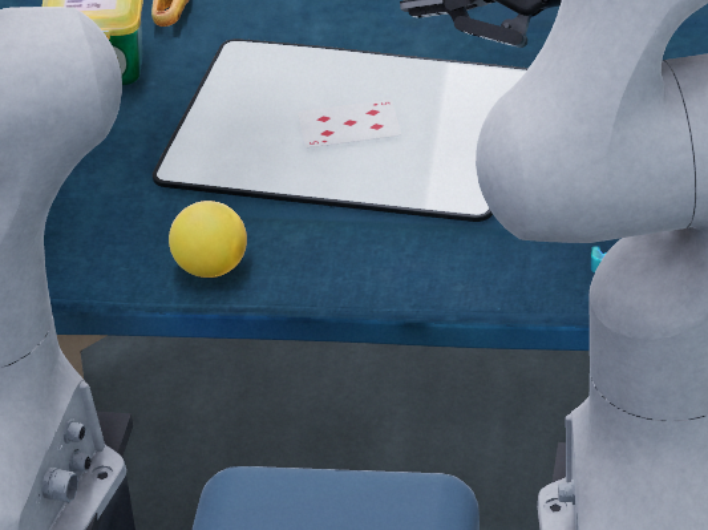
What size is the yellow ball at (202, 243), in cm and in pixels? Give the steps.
Physical size ≈ 6.3 cm
Edge pixels: (180, 266), (234, 211)
Size in pixels = √((234 − 180)² + (266 − 211)²) = 77 px
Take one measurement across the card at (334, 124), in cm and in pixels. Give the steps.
Physical size ≈ 8.5 cm
Edge pixels: (301, 129), (397, 117)
Size in pixels = √((397 − 301)² + (129 − 117)²) = 97 px
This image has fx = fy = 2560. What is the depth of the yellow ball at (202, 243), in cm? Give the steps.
Depth = focal length × physical size / size in pixels = 2560 × 6.3 / 77 = 209.5 cm
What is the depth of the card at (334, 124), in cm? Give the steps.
Depth = focal length × physical size / size in pixels = 2560 × 8.5 / 97 = 224.3 cm
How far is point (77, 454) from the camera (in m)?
1.888
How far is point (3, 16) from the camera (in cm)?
171.6
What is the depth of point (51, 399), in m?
1.855
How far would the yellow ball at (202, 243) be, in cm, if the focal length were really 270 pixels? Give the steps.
Depth = focal length × physical size / size in pixels = 270 × 6.3 / 77 = 22.1 cm
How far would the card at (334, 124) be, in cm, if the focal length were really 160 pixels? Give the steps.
Depth = focal length × physical size / size in pixels = 160 × 8.5 / 97 = 14.0 cm
